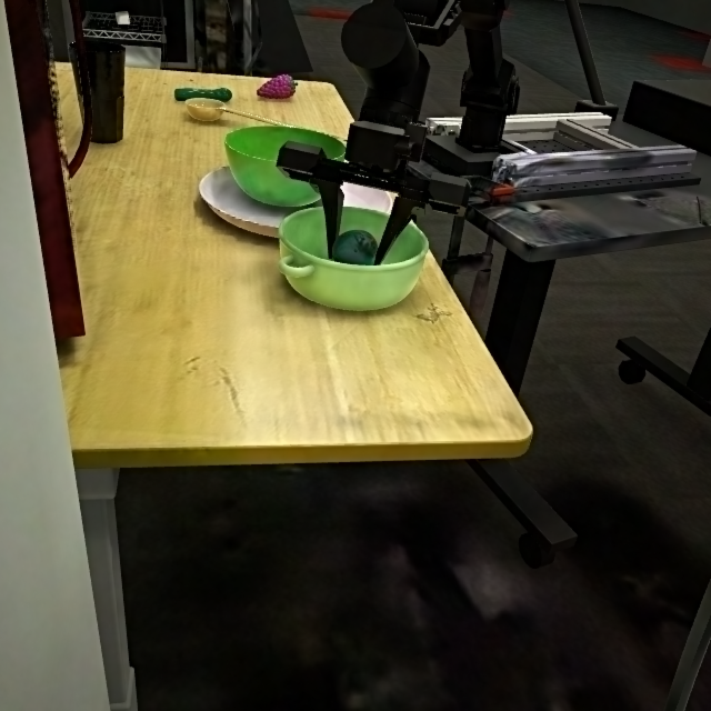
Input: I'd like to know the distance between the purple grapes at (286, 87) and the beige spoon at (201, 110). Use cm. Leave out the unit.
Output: 24.6
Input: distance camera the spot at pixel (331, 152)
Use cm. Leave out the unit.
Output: 98.2
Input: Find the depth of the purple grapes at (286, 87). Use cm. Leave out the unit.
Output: 139.4
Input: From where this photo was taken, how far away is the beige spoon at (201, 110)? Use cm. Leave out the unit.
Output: 120.9
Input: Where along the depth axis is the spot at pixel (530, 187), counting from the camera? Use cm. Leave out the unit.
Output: 116.9
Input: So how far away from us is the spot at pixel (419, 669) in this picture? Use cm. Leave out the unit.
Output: 132.9
